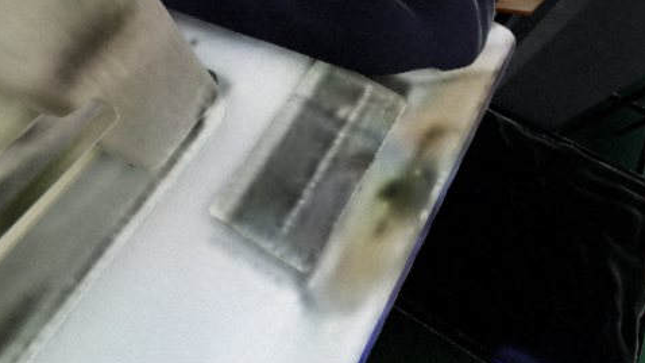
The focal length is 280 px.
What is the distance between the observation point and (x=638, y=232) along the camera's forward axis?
509 millimetres

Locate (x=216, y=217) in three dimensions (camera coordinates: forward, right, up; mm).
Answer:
(141, -53, -18)

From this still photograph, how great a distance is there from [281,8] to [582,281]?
0.602 m

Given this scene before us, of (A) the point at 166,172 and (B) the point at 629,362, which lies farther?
(B) the point at 629,362

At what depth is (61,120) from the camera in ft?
0.342

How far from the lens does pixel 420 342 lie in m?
0.800

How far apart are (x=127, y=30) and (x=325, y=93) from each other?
95mm

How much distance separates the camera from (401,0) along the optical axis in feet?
0.493

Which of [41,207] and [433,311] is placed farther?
[433,311]

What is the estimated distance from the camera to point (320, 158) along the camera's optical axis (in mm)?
152

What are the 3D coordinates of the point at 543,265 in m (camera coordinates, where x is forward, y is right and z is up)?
(0.472, 0.362, -0.138)

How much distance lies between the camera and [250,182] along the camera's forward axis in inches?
5.78

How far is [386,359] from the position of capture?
2.575 ft

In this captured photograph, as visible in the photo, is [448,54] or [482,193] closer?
[448,54]

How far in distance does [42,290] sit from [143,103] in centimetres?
10.0

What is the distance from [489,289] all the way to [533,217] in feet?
0.491

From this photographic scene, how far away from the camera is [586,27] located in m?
0.422
